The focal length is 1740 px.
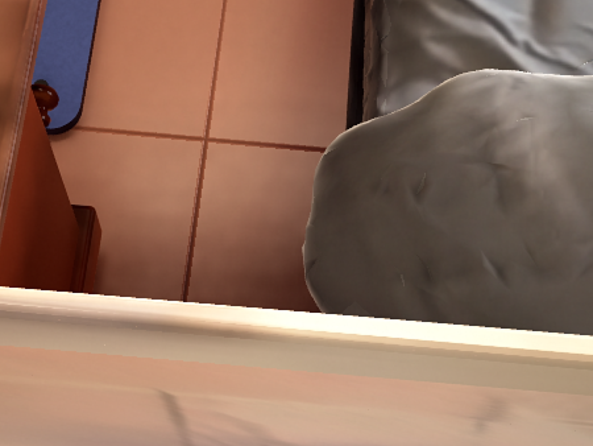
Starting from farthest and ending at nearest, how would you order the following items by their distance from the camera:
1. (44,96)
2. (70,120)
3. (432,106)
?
(70,120), (44,96), (432,106)

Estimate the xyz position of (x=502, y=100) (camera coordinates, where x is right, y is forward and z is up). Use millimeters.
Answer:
(124, 1051, 73)

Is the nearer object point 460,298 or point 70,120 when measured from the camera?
point 460,298

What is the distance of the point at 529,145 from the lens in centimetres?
102.2

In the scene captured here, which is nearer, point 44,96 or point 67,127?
point 44,96

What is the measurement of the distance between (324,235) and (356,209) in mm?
26

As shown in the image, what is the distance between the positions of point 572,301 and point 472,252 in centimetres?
6.3

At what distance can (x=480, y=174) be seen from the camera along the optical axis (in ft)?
3.350

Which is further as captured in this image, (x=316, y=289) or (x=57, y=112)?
(x=57, y=112)

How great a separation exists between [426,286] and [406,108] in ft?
0.427

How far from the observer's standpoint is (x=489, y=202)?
1.012m

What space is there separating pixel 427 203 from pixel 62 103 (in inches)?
32.76

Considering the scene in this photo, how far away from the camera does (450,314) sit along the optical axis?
100.4 centimetres

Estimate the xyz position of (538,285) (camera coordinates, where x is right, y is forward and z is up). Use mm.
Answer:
(138, 995, -36)

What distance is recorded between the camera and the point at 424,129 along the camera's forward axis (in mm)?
1049

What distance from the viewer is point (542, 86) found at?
41.46 inches

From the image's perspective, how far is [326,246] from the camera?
103.7 centimetres

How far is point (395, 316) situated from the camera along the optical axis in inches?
40.35

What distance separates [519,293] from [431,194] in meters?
0.077

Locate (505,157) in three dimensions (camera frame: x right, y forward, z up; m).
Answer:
(0.123, 1.025, 0.038)

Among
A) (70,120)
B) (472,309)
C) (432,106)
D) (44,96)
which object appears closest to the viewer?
(472,309)

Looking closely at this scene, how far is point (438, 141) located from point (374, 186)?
4.7 cm

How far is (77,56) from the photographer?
179.5 cm
